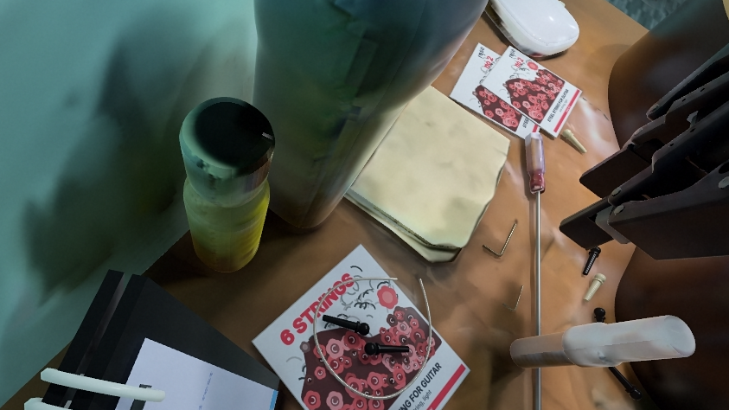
**Please determine how far apart the small slim bottle seen at 617,345 and the string package seen at 527,75 are. (Unit: cm) Answer in JSON.**
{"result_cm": 29.7}

**Please determine how far apart the spot at 394,380 and the spot at 355,202 are. (Unit: cm) Answer in JSON.**
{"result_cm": 11.8}

**Please determine how far apart the spot at 379,190 and the spot at 693,319 are. (Unit: cm) Answer in JSON.**
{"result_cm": 21.8}

**Please determine how far apart the spot at 676,353 and the spot at 722,6 are. (Unit: cm) Answer in JSON.**
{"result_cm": 34.4}

**Of the string package seen at 527,75 and the small slim bottle seen at 617,345, which sits deeper in the scene? Answer in JSON.**
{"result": "string package"}

**Compare the spot at 262,179 with the spot at 355,202: which one is closer to the camera? Answer in JSON.**
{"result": "spot at 262,179"}

**For this photo, is the spot at 693,319 or the spot at 722,6 closer to the camera? Answer in JSON.**
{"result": "spot at 693,319"}

**In this image, which is closer: the spot at 379,190 or the spot at 676,353? Answer in JSON.**
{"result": "spot at 676,353"}

